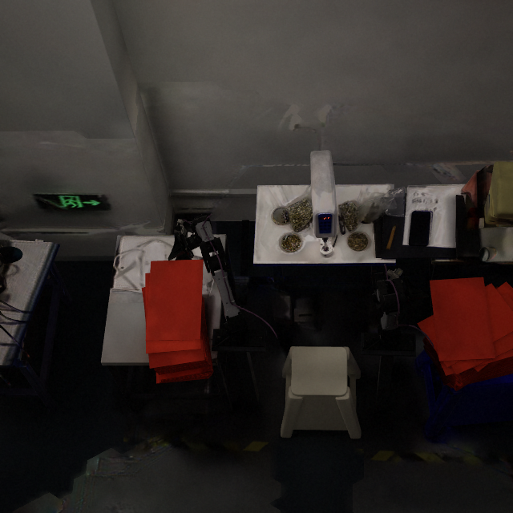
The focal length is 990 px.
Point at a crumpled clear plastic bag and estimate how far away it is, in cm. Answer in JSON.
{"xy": [396, 200], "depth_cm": 438.7}
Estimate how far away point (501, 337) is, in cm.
408.3
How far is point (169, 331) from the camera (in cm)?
410.1
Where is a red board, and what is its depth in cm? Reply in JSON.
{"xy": [175, 302], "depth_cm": 416.1}
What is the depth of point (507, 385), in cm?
432.7
